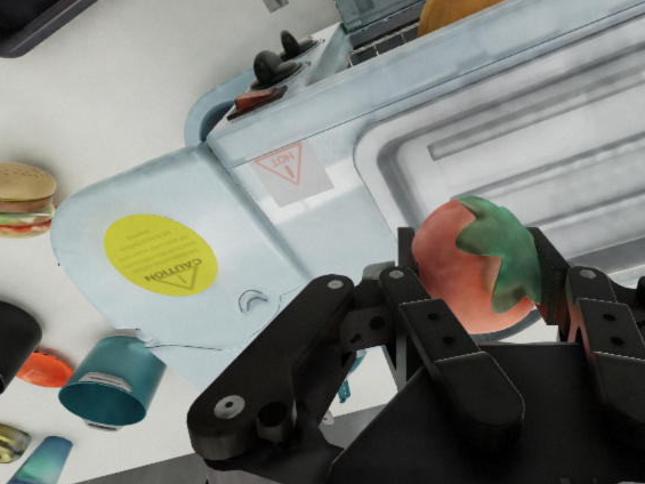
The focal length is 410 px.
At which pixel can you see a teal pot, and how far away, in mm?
(90,394), 689 mm

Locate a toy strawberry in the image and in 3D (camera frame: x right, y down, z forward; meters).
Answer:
[493, 243], at (0.054, 0.000, 0.119)

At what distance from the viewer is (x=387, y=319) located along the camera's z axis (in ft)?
0.402

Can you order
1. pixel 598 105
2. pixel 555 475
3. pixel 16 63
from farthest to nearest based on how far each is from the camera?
pixel 16 63 → pixel 598 105 → pixel 555 475

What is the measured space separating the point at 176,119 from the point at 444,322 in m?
0.399

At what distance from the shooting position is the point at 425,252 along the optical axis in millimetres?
129

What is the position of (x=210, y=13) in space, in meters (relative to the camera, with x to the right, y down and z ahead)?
(-0.090, -0.197, 0.355)

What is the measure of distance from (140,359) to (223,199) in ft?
1.654

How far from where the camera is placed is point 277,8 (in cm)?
34.2

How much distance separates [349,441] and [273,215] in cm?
97.5

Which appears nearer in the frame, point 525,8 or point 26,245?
point 525,8

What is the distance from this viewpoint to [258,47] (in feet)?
1.202

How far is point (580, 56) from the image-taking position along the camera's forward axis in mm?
145

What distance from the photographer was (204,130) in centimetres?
38.3

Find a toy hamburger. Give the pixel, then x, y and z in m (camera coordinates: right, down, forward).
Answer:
[15, 212], at (-0.287, -0.033, 0.454)

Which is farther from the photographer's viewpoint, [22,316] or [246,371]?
[22,316]

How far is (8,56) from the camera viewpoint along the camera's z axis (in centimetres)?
37.9

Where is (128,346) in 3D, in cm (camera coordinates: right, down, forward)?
(-26.1, 14.1, 65.0)

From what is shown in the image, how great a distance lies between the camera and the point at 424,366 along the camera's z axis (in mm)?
94

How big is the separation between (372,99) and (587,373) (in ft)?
0.450
